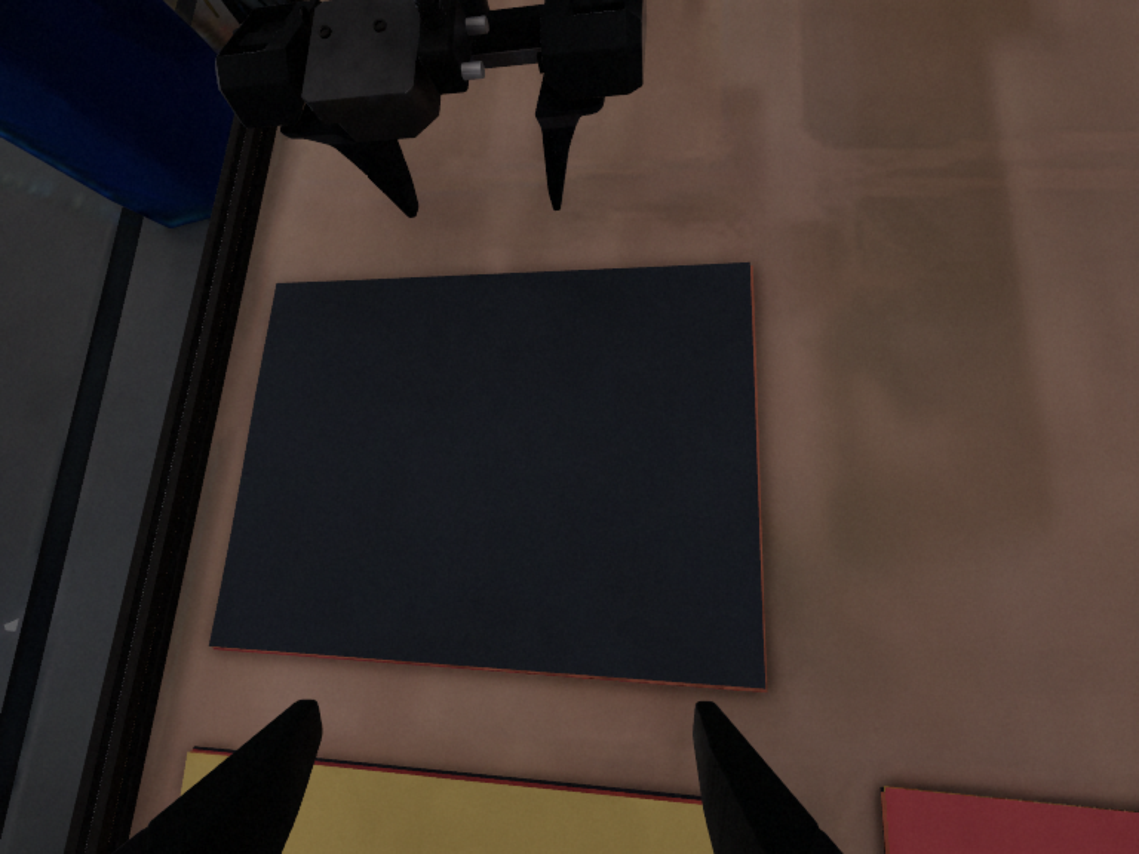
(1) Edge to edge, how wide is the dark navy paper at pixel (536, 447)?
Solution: 304 millimeters
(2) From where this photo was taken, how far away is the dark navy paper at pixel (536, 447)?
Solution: 327 millimeters
